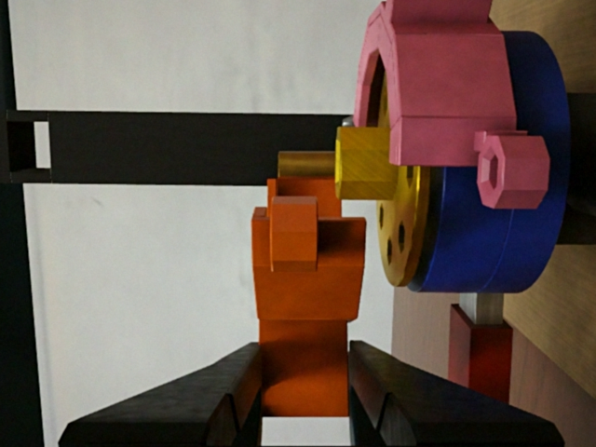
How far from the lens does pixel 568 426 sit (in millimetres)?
219

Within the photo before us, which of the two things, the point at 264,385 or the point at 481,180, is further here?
the point at 264,385

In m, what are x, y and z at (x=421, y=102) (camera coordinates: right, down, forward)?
(0.026, -0.026, 0.126)

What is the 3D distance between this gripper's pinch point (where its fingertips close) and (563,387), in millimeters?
119

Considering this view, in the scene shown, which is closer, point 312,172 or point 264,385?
point 264,385

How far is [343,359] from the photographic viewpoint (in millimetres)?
151

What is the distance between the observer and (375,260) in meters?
0.594

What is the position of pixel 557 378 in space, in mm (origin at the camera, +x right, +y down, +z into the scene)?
(100, 60, 229)

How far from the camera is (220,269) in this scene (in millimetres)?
597

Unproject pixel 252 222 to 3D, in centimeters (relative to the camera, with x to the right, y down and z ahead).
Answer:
(-1.0, 0.0, 12.8)

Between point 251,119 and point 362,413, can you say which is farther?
point 251,119

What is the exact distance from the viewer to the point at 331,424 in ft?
2.055

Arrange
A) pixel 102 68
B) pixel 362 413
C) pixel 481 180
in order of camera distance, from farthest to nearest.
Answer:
pixel 102 68
pixel 362 413
pixel 481 180

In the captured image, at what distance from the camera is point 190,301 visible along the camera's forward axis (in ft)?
1.981

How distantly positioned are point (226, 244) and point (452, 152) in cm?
47.9

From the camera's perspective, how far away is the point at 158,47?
1.835 feet

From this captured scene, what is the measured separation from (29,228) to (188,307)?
0.177m

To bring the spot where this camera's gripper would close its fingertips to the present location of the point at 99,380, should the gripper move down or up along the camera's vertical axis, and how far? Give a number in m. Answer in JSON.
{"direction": "down", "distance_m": 0.125}

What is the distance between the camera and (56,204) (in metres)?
0.588

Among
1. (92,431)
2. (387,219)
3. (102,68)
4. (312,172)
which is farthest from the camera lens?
(102,68)

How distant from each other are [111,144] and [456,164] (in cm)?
16.1

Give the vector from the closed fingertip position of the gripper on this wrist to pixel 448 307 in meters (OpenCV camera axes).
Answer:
(0.097, 0.016, 0.229)

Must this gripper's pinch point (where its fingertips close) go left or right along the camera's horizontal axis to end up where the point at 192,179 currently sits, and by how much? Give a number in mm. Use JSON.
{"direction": "left", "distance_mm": 46}

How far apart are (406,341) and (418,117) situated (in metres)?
0.431

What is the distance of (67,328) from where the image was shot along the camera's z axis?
0.611 meters

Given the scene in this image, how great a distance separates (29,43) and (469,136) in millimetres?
544

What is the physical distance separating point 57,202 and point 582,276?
0.519m
